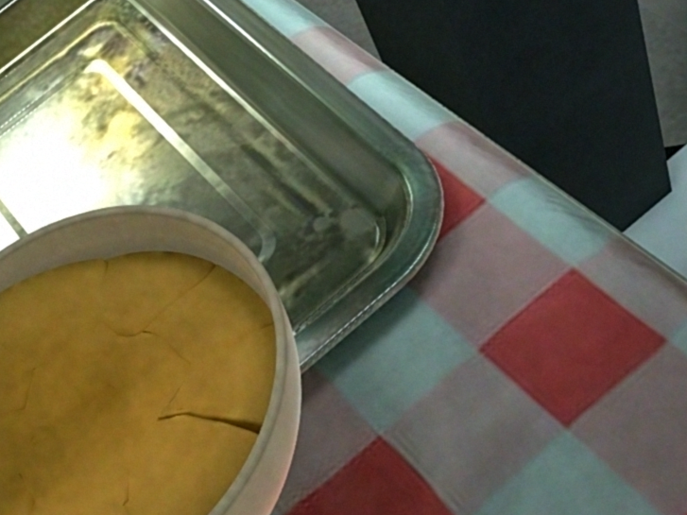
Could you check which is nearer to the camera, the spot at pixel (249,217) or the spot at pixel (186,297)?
spot at pixel (186,297)
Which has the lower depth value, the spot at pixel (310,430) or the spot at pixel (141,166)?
spot at pixel (310,430)
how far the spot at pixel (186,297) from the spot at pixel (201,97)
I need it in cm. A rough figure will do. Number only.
18
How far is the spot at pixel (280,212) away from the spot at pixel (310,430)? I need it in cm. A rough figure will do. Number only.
9
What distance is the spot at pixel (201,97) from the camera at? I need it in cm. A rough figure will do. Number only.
51
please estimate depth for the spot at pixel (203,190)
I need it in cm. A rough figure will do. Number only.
48
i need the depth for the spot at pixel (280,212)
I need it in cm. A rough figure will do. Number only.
46
